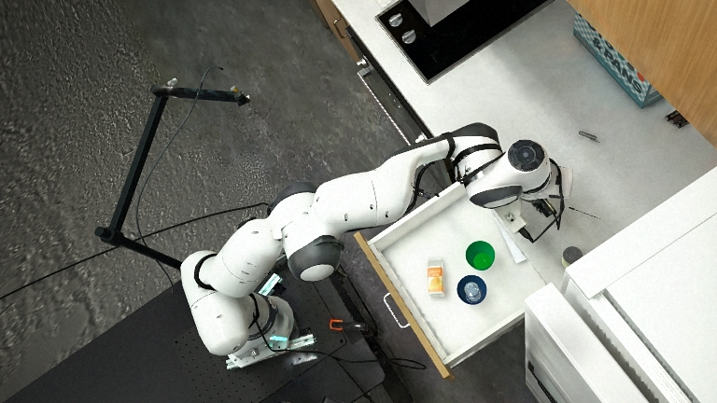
**Of the two, the green cup at (482, 259) and the spot at pixel (478, 123), which one is farther back?**
the green cup at (482, 259)

**Depth reading at the spot at pixel (664, 159)?**
about 4.9 feet

**How far is it from the green cup at (482, 259) over to the spot at pixel (359, 171)?**
about 3.6 feet

**Pick the farther one: the spot at pixel (443, 333) or the spot at pixel (359, 171).**
the spot at pixel (359, 171)

**Say whether the spot at pixel (716, 227) is located less than 3 feet from the camera that shot this.**
yes

**From the camera, how far is the spot at pixel (165, 250)?**
about 9.2 feet

**The spot at pixel (664, 159) is how far from the spot at pixel (443, 333)?**
about 2.3 feet

**Is the separation between the spot at pixel (409, 100) and the camera under 4 feet?**
no

